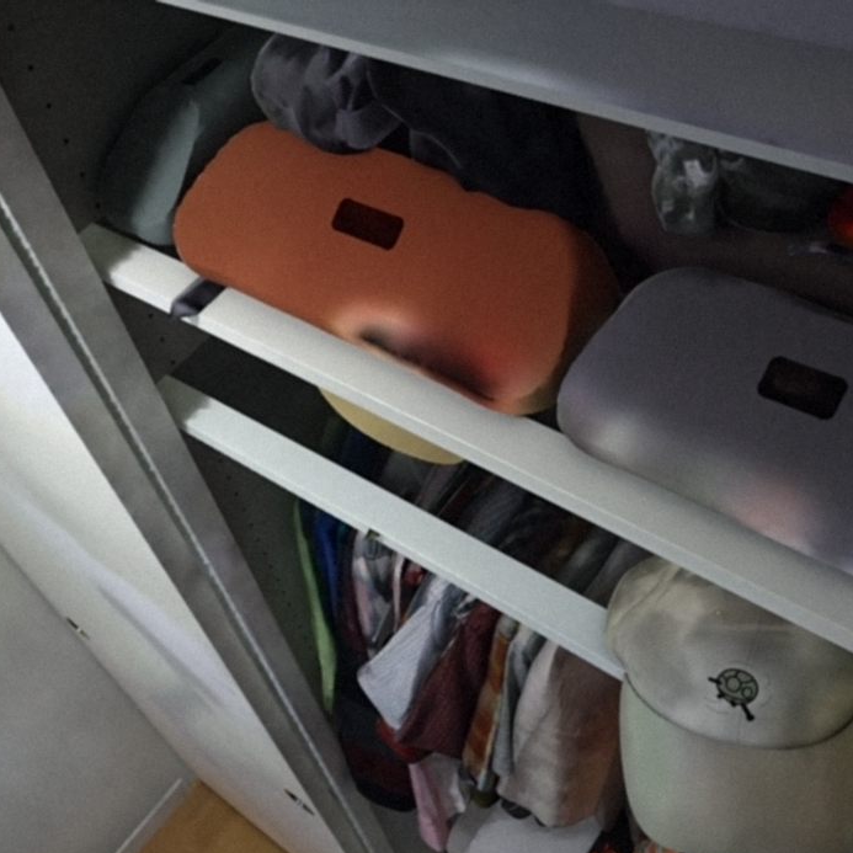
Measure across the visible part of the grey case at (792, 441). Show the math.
True size ≈ 12.0 cm
Opposite edges: (752, 529), (850, 316)
Apparent size = √((850 - 752)² + (529 - 316)²) = 234 px
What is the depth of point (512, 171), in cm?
61.3
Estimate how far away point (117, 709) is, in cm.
233.0
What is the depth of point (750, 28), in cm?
13.5
